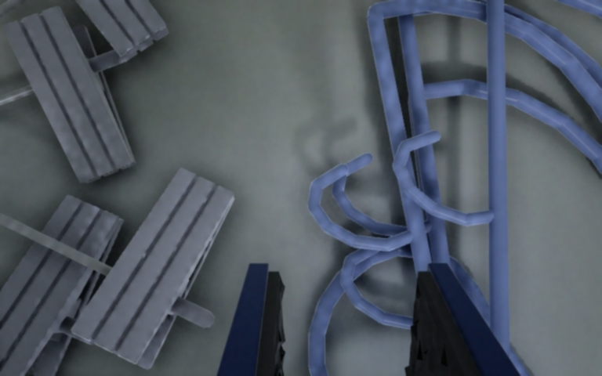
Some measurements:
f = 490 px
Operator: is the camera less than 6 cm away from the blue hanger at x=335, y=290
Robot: no
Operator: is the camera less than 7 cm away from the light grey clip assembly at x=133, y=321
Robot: no
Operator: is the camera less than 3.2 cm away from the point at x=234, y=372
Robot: no
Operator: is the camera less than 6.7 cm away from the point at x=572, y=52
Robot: no
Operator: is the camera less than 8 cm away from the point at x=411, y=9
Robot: no
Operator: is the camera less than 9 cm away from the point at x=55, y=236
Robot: no
